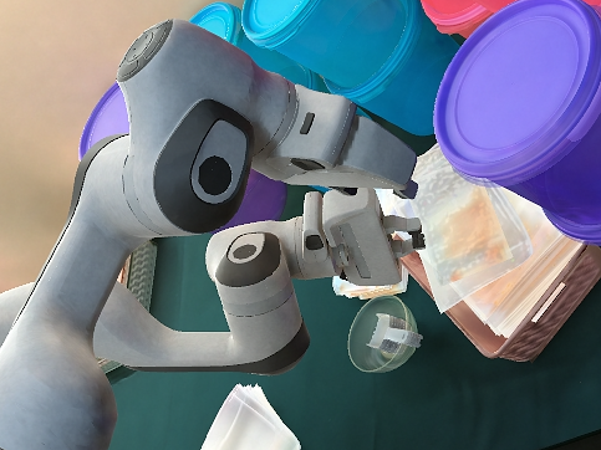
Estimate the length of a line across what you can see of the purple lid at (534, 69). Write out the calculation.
Actual size ~ 20.7 cm
Opposite edges: (445, 158), (594, 10)
Size in the image = sqrt((594 - 445)**2 + (158 - 10)**2) = 210 px
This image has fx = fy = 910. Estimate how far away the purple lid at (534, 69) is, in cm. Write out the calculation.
Depth = focal length * actual size / size in the image = 910 * 20.7 / 210 = 89.7 cm
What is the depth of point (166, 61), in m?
0.737
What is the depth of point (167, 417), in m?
1.840
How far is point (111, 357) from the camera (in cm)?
120.3
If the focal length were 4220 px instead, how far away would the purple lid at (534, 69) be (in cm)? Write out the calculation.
Depth = focal length * actual size / size in the image = 4220 * 20.7 / 210 = 416.0 cm
